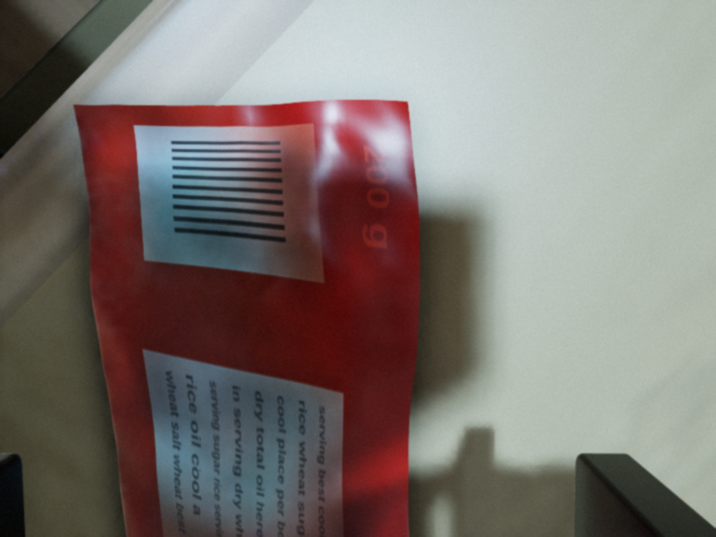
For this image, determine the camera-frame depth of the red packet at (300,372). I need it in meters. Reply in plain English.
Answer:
The distance between the camera and the red packet at (300,372) comes out to 0.113 meters.
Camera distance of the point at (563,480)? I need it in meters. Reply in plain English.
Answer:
From the lens, the point at (563,480) is about 0.142 meters away.
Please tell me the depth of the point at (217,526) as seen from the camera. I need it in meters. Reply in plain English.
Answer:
The camera sees the point at (217,526) at a depth of 0.118 meters.
